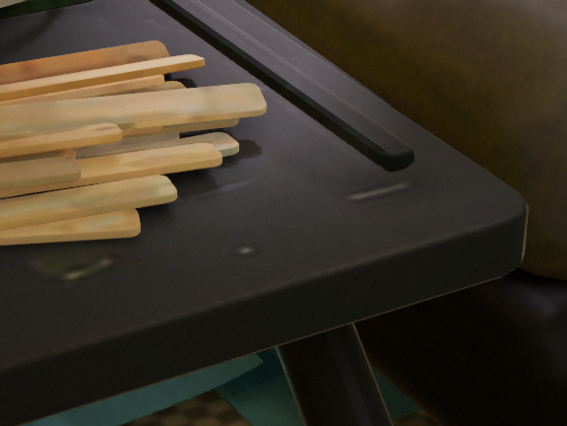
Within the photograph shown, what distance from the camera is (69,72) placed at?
483 millimetres

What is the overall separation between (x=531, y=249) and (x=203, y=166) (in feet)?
0.633

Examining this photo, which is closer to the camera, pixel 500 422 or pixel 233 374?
pixel 500 422

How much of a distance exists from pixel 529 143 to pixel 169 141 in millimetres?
166

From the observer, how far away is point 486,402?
2.012ft

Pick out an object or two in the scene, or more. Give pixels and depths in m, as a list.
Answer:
- plain wooden stick (177,64): 0.480 m

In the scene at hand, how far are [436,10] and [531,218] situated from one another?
0.081 meters

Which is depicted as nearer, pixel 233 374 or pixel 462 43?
pixel 462 43

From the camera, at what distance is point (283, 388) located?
0.756 meters

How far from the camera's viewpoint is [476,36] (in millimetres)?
608

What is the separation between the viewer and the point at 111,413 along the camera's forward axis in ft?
2.404

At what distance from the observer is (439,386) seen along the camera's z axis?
0.636 m

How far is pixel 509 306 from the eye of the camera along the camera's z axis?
613mm

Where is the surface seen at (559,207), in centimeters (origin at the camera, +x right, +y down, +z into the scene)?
(8.6, -0.2, 58.7)

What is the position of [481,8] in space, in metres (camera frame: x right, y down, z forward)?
(0.064, -0.066, 0.615)

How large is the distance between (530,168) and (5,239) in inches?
8.75

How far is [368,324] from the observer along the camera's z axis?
66.9 centimetres

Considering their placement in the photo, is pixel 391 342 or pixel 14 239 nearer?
pixel 14 239
